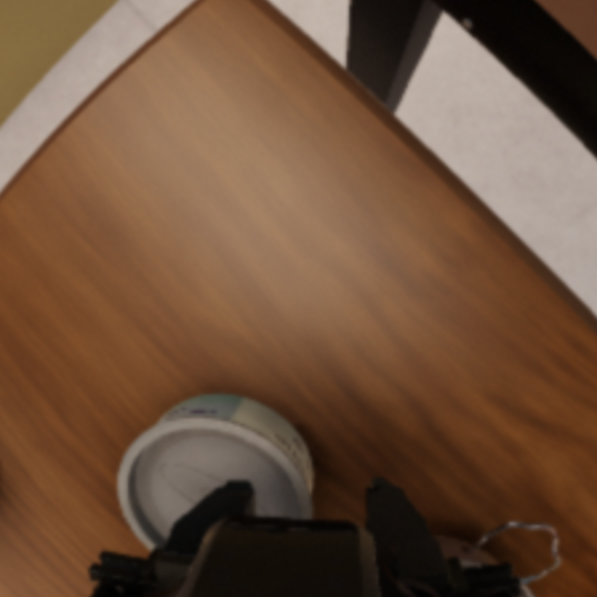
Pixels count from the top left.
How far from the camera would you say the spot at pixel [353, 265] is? From where the picture was taken, the spot at pixel [353, 265] is about 0.184 m away.
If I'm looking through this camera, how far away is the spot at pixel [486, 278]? The z-distance from the camera to the spot at pixel [486, 278] is 0.181 m.
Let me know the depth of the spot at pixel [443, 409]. Measured from the camera, the spot at pixel [443, 409] is 0.188 m away.
